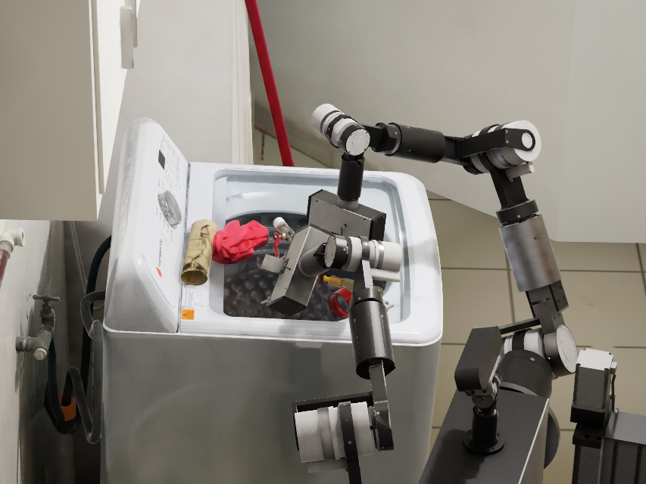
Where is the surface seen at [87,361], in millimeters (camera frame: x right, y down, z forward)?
(-486, 246, 4776)

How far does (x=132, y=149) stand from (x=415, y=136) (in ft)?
2.090

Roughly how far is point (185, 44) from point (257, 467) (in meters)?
0.921

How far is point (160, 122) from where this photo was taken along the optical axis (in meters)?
4.875

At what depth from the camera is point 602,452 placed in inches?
151.79

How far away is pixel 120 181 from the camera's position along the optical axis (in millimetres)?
4522

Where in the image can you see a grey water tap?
(37,349)

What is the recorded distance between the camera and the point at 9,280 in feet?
13.691

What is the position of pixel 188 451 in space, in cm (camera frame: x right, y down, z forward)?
(-25.5, 40.0, 441.0)

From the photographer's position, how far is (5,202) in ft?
10.497

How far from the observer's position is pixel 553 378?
14.271ft

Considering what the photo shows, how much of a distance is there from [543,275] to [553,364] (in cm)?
16.7

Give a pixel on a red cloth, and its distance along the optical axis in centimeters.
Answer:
[236, 249], 445.9 centimeters

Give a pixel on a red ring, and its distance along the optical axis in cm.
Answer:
(341, 293), 429.0 cm

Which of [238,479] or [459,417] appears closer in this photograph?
[459,417]

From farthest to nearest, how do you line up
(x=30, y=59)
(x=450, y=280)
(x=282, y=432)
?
(x=450, y=280)
(x=282, y=432)
(x=30, y=59)

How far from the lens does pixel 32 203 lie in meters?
3.200

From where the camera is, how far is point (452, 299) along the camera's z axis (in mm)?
6086

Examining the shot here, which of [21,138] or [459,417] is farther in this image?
[459,417]

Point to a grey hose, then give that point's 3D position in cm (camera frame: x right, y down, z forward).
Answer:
(76, 384), at (-48.4, 28.0, 453.9)

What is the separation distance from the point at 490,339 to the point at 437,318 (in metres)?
0.471

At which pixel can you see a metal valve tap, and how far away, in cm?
[283,233], 451.8 cm
